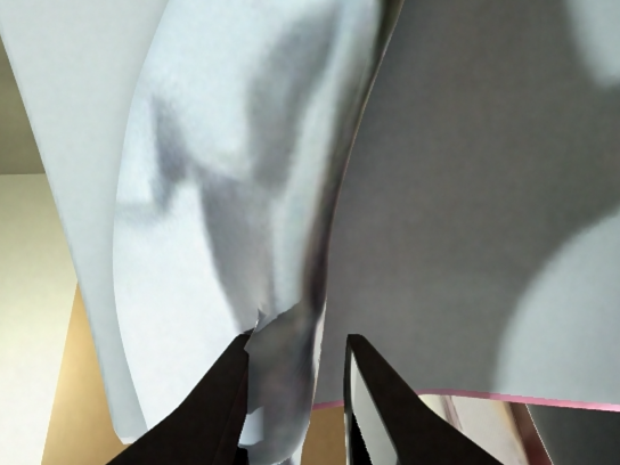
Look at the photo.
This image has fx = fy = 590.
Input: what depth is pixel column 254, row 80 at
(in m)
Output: 0.10 meters
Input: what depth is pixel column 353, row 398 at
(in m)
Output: 0.10 meters
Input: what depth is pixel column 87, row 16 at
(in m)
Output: 0.11 meters
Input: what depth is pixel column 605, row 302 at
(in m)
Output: 0.16 meters
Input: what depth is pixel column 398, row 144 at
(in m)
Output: 0.13 meters
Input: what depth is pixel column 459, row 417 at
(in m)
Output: 1.40 meters
